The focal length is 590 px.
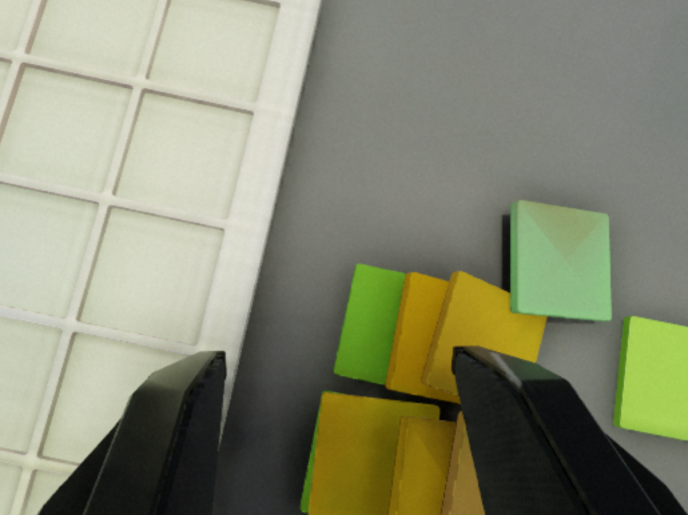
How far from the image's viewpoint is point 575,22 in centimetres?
16.0

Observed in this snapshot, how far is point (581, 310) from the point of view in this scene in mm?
140

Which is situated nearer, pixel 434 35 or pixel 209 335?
pixel 209 335

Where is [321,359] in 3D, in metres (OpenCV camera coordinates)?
(-0.005, 0.024, 0.139)

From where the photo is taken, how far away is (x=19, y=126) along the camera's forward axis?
14.1 cm

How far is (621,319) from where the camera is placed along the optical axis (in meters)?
0.146

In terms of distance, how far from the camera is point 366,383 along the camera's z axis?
139 mm

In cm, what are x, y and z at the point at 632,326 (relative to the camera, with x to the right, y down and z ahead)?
(6.9, 1.7, 14.2)

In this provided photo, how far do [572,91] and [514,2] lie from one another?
0.029 m

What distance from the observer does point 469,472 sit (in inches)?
4.94

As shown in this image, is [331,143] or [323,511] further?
[331,143]

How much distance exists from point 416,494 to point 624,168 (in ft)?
0.320

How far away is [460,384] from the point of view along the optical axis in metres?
0.106

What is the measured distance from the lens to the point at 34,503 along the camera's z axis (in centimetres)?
12.7

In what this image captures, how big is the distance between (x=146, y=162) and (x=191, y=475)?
0.089m

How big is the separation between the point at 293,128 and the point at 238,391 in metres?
0.066
